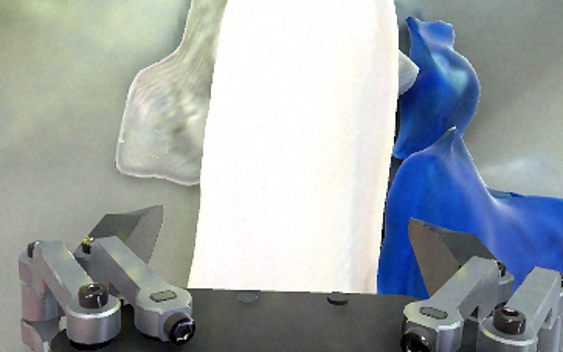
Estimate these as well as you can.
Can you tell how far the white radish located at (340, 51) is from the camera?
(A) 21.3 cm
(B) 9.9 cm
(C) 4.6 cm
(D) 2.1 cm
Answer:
A
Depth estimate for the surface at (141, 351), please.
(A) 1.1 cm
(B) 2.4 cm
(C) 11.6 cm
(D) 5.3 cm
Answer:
C
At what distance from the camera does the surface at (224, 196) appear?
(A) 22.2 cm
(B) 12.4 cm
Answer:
A
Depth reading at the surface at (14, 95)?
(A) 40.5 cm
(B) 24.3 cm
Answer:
B
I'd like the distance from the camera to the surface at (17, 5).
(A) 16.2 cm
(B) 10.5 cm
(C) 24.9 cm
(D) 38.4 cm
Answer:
C
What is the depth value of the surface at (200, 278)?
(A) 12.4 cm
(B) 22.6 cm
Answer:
B
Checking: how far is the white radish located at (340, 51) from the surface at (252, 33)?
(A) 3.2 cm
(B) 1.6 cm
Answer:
A
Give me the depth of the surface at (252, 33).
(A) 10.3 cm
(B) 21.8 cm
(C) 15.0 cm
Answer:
B
